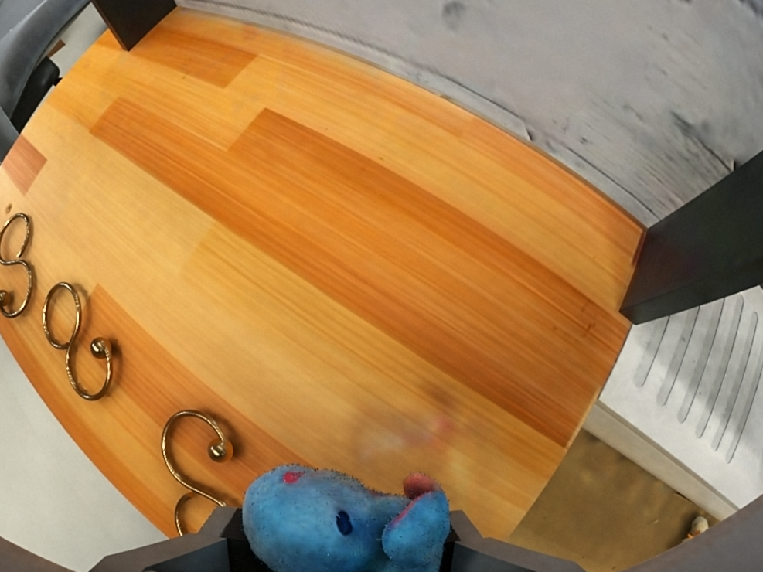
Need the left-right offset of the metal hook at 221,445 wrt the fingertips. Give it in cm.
Left by 4.6 cm.
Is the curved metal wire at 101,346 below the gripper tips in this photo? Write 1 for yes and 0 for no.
0.
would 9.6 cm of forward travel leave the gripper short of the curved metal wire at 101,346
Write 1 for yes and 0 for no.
0
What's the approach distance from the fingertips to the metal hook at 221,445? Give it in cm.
5.7 cm.
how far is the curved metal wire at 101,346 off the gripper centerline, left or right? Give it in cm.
Left by 10.8 cm.
